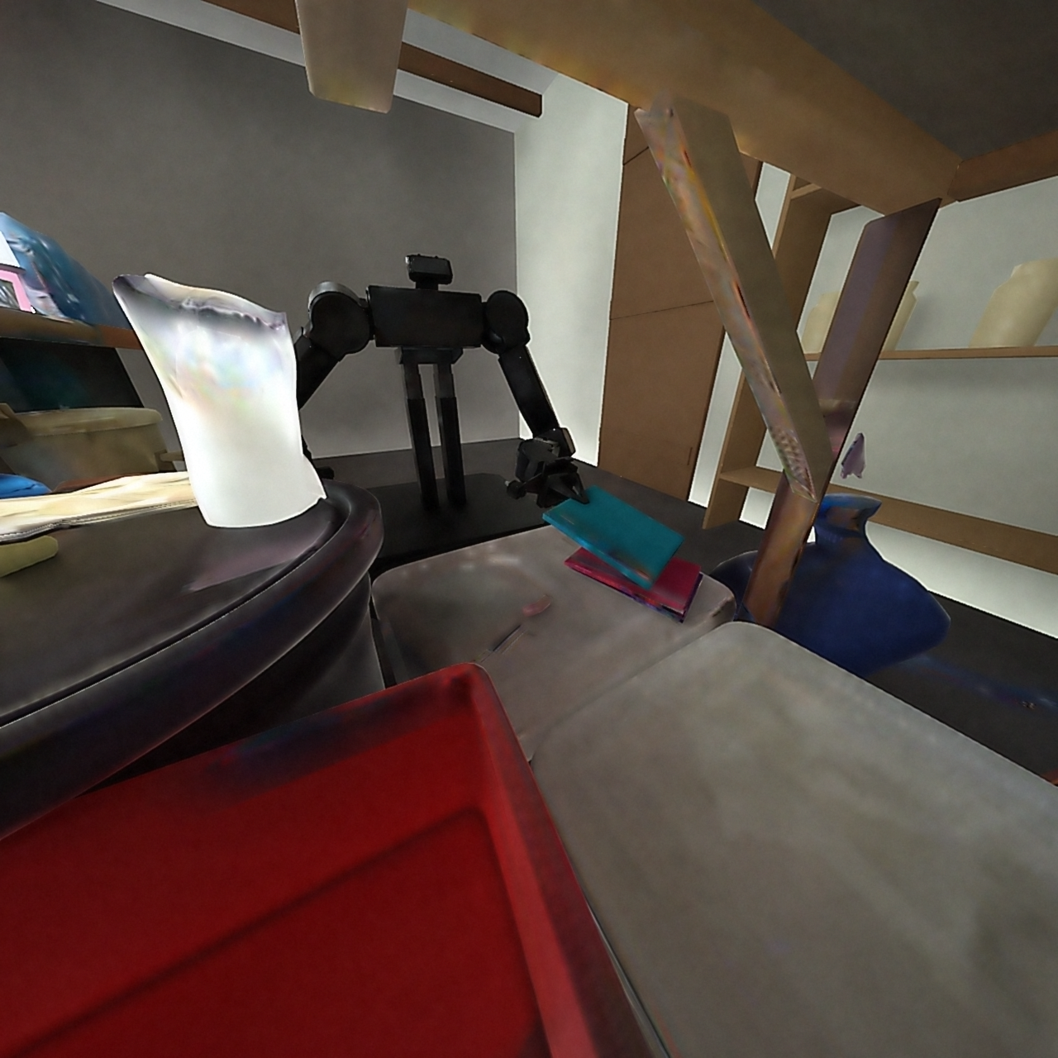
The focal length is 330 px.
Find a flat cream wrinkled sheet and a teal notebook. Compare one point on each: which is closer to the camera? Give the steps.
Flat cream wrinkled sheet: at (37, 509), depth ≈ 29.6 cm
Teal notebook: at (638, 542), depth ≈ 52.8 cm
Compare the depths: 29.6 < 52.8
Closer to the camera: flat cream wrinkled sheet
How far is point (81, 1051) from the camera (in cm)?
18.2
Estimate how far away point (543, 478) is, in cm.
63.9
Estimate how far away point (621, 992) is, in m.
0.109
